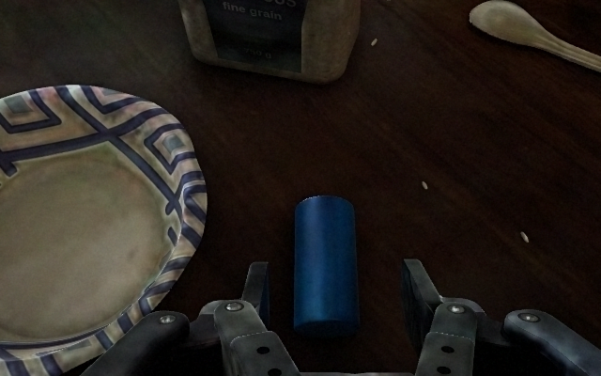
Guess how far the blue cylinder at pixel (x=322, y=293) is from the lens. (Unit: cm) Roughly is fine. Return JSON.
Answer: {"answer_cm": 22}
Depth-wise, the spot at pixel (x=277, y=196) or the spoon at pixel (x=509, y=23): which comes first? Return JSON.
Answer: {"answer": "spot at pixel (x=277, y=196)"}
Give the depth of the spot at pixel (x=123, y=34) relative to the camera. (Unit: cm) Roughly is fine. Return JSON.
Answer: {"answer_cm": 34}
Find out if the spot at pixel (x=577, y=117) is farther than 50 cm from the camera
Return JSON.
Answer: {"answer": false}
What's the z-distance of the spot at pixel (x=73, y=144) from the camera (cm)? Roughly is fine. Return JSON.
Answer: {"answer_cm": 28}
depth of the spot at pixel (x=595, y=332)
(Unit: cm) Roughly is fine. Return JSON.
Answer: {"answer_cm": 25}
